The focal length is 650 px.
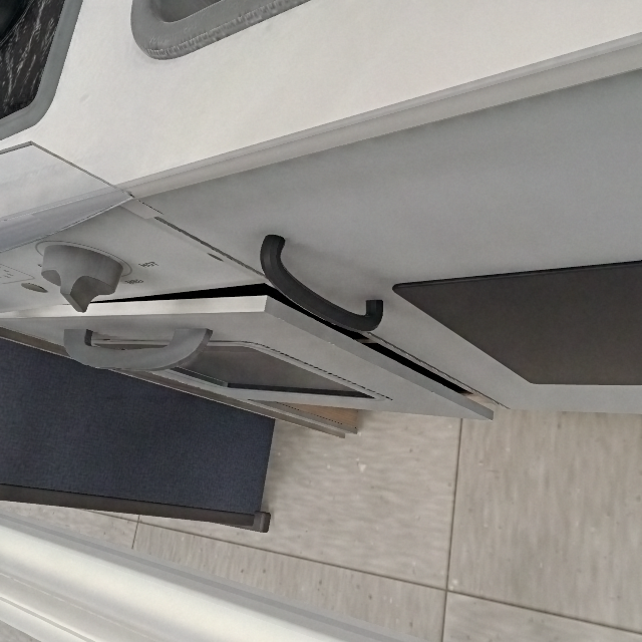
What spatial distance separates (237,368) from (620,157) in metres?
0.42

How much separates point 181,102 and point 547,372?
0.30 metres

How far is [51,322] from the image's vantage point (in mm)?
487

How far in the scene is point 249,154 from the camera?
0.638 ft

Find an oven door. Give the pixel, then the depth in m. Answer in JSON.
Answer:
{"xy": [344, 375], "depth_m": 0.482}

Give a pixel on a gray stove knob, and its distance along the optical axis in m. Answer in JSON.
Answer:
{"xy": [83, 272], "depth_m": 0.324}

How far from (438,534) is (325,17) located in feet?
2.47

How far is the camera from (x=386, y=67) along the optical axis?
168 mm

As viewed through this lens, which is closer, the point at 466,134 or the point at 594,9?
the point at 594,9

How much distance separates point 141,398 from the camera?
0.86m

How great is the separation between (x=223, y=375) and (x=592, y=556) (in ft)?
1.50

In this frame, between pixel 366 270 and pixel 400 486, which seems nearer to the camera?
pixel 366 270

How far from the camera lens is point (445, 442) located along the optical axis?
0.86 meters

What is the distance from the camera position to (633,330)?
1.033ft

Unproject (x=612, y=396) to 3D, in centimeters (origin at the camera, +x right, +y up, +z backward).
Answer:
(21.1, -5.5, -47.0)

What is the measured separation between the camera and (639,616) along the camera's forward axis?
0.68m

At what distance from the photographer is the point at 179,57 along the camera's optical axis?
23.2 cm

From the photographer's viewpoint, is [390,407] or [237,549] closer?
[390,407]

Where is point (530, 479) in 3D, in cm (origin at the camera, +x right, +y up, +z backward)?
(25.3, -19.2, -78.5)
